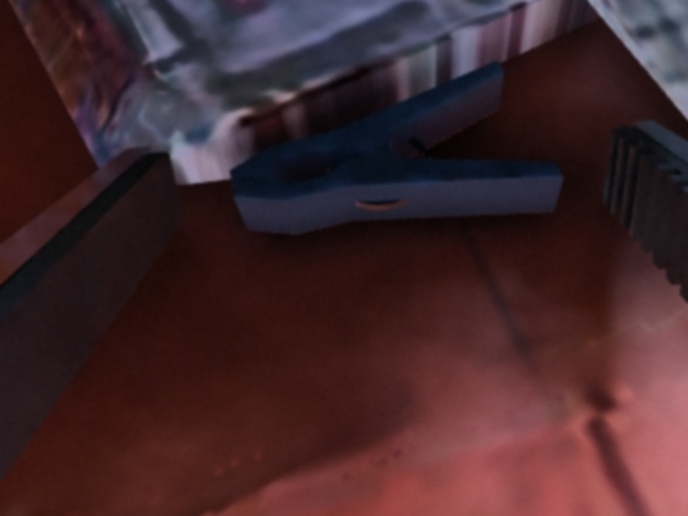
**Question:** How far is pixel x=140, y=198 from me, looking through this camera? Roughly is fine. Reply in plain English.
**Answer:** 3 inches.

**Question:** How far is the blue clothes peg seen at x=337, y=163 from me, looking through this camera? Roughly is fine. Reply in plain English.
**Answer:** 4 inches.

**Question:** How far is pixel x=522, y=190 from me, looking through this camera? Roughly is fine. Reply in plain English.
**Answer:** 4 inches.

**Question:** How far is pixel x=27, y=7 from me, looking through this camera? Roughly is fine. Reply in plain English.
**Answer:** 6 inches.

**Question:** How far is pixel x=164, y=125 from me, looking through this camera? Roughly is fine. Reply in plain English.
**Answer:** 4 inches.

